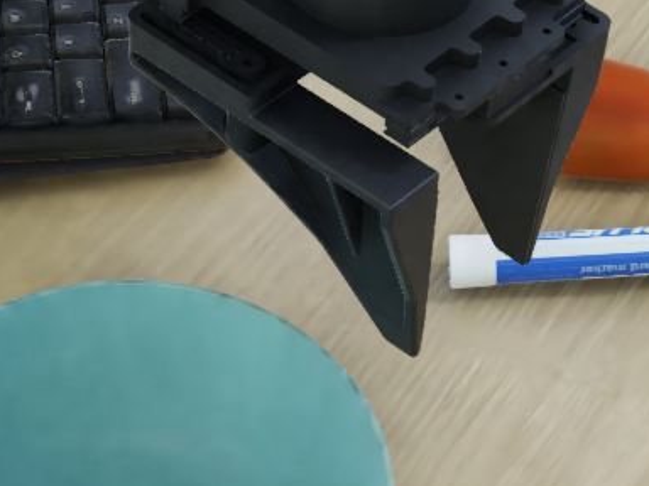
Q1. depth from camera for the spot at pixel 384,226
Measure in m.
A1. 0.681

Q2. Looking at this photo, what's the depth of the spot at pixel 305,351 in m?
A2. 0.766

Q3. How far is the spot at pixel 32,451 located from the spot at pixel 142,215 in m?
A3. 0.120

